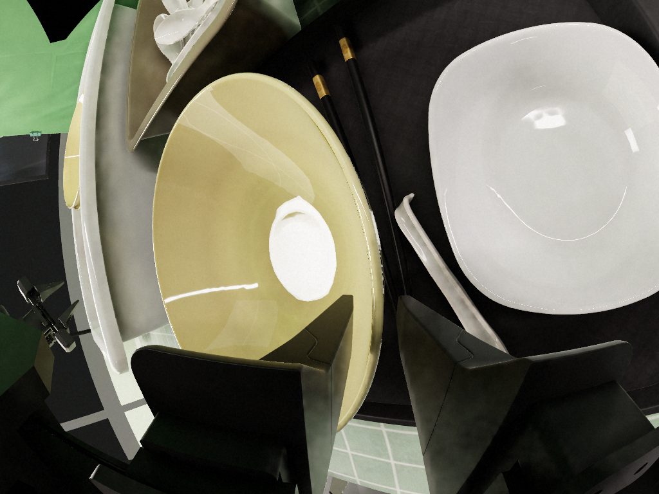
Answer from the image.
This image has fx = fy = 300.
From the lens, the white spoon near 463,299 is about 14.7 centimetres away.
From the lens, the spot at 490,34 is about 11.8 centimetres away.
From the lens, the black chopstick near 374,142 is about 17.1 centimetres away.
From the lens, the white square bowl near 541,123 is about 11.0 centimetres away.
From the lens, the spot at 407,226 is about 16.0 centimetres away.
From the lens, the spot at 331,123 is about 18.8 centimetres away.
A string stretched from the spot at 140,455 to the white spoon near 463,299 would measure 15.3 centimetres.
The spot at 140,455 appears at a camera distance of 3.5 centimetres.
